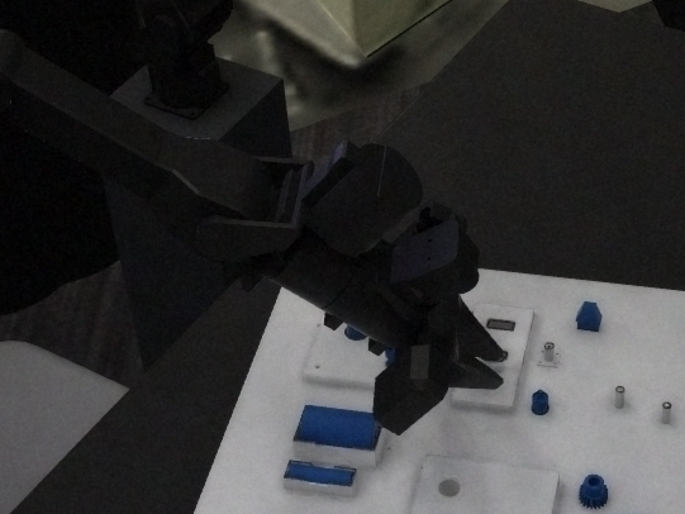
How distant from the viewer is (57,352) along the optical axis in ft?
8.326

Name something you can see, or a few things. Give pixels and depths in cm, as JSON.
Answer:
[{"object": "large blue cylinder", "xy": [313, 420], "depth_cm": 133.4}]

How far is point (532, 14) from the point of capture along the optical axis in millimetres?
1798

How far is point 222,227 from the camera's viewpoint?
3.882 feet

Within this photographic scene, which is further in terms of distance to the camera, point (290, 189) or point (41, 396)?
point (41, 396)

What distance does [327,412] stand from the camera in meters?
1.338

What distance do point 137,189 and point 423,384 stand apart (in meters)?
0.241

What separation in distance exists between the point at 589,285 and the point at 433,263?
29.8 cm

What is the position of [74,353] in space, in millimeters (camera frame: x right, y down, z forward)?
(-394, 143, 2533)

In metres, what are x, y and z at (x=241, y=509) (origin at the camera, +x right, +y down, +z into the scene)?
(-0.078, 0.194, 1.315)

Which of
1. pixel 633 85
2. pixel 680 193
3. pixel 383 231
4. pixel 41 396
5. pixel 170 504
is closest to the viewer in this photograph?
pixel 383 231

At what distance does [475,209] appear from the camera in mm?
1569

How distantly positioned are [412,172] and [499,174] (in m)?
0.416

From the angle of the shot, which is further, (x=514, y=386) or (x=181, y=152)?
(x=514, y=386)

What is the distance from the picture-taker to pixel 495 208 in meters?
1.568

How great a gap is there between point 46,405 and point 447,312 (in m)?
0.970

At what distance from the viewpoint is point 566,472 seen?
1.317 metres

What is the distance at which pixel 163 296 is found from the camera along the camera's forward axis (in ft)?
6.066
